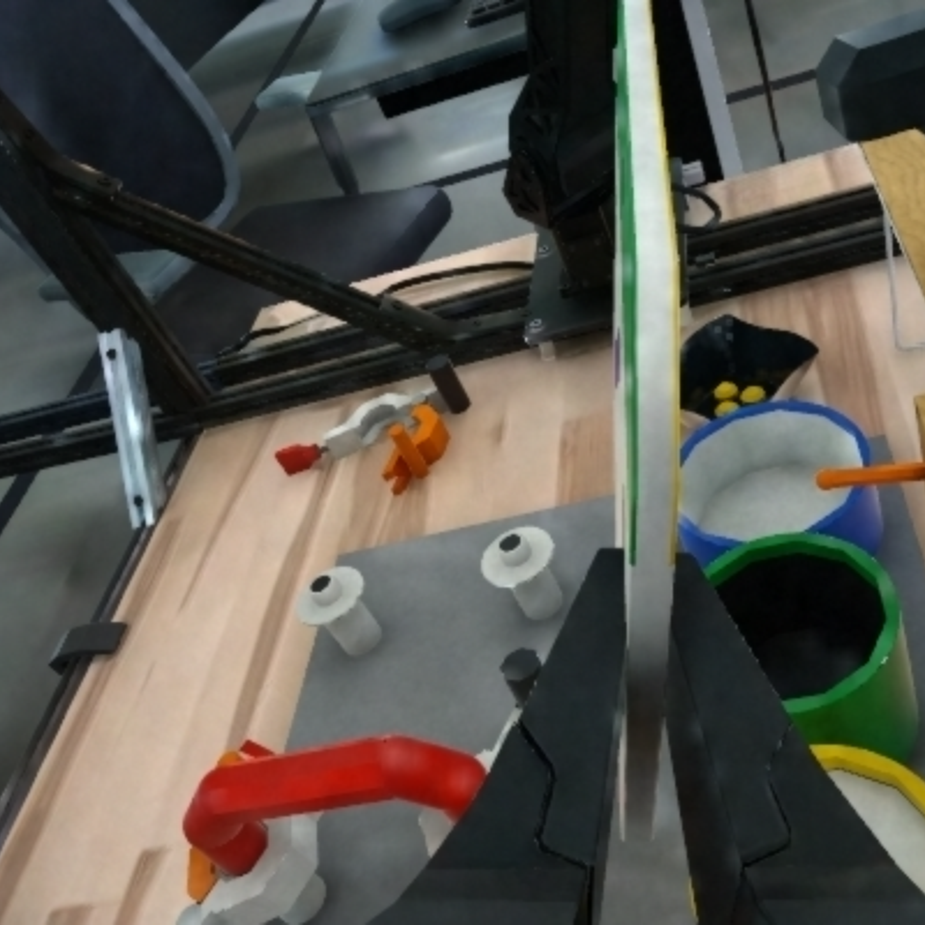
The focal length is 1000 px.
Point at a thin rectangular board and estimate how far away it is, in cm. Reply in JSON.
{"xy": [653, 535], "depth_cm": 10.7}
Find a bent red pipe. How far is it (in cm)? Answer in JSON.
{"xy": [308, 773], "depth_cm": 37.8}
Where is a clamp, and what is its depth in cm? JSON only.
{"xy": [350, 435], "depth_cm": 72.4}
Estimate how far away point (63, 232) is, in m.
0.712
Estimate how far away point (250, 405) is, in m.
0.815
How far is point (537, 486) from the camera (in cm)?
64.4
